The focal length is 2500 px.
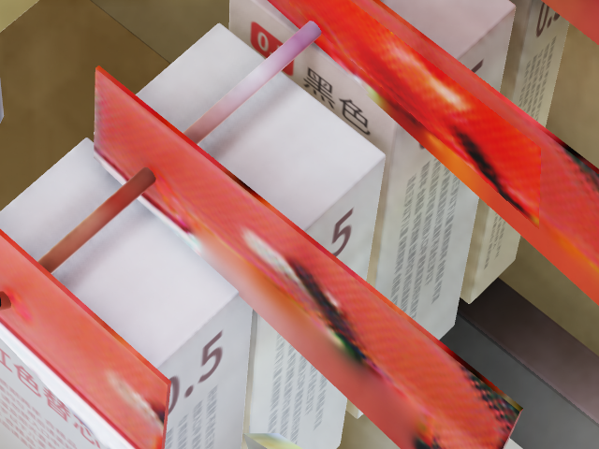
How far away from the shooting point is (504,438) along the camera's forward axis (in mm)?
476

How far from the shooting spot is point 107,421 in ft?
1.64

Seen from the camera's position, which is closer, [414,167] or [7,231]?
[7,231]

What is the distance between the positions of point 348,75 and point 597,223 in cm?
7.2

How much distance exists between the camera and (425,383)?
0.49 meters

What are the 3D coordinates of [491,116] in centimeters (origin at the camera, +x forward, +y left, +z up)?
(50.7, -3.9, 2.2)

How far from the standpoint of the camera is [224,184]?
49.9 cm

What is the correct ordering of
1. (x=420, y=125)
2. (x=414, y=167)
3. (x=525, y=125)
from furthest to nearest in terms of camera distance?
(x=414, y=167) → (x=420, y=125) → (x=525, y=125)

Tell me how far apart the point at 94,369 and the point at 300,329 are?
0.154ft

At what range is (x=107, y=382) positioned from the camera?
48.9 centimetres

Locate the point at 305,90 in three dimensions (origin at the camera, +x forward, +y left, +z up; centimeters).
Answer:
(56.1, -0.1, 3.0)

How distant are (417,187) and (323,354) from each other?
8.0cm

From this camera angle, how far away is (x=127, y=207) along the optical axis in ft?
1.75

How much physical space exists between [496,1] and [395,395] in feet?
0.34

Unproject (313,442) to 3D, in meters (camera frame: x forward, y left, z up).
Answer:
(0.648, -0.004, -0.057)

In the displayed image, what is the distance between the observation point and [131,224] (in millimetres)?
530

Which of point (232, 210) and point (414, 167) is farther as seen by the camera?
point (414, 167)

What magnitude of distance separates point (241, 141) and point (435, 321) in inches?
5.47

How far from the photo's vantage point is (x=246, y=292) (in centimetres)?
52.1

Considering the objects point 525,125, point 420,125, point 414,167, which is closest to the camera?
point 525,125

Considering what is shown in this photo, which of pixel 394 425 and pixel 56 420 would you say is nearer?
pixel 394 425

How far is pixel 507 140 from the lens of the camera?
1.667 ft
